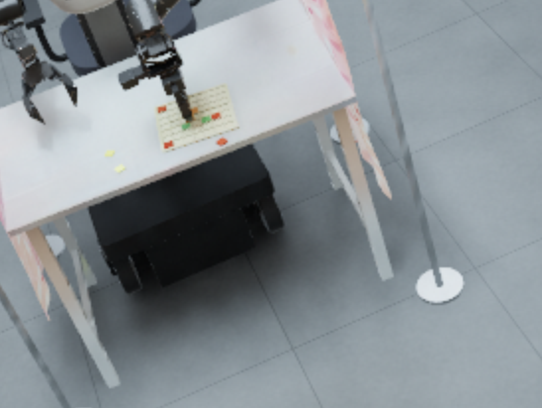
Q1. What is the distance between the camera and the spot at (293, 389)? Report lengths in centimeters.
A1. 350 cm

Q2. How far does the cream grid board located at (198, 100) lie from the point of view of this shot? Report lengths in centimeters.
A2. 338 cm

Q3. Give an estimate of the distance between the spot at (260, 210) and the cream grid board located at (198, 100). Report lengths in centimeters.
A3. 67 cm

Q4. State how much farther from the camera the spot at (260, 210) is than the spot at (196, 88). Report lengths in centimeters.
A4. 52 cm

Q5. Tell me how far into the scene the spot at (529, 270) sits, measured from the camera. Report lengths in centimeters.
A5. 360 cm

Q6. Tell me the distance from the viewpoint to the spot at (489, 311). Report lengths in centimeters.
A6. 353 cm

